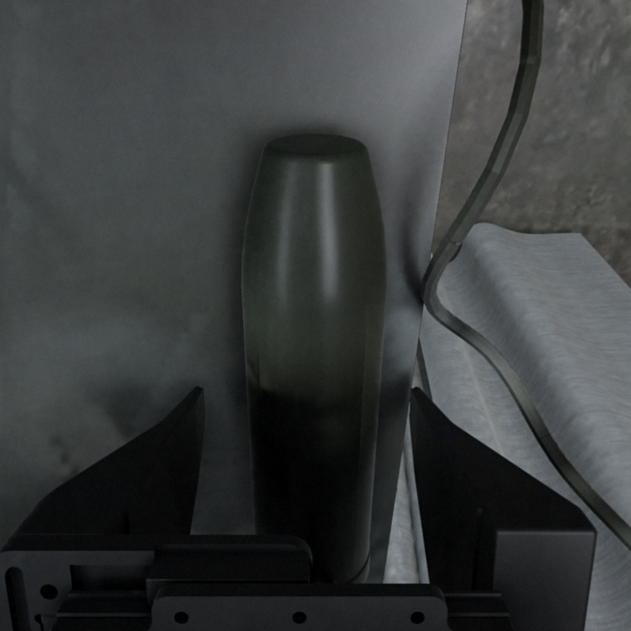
[request] Guess how far the dark cylinder located at [294, 443] is from the lens.
[reply] 6.4 inches.
[request] What's the spatial distance between the surface at [244, 559] and the dark cylinder located at [294, 443]?
[reply] 2.1 inches.
[request] For my depth test, please say which of the surface at [13, 18] and the surface at [575, 214] is the farther object.
[reply] The surface at [575, 214].
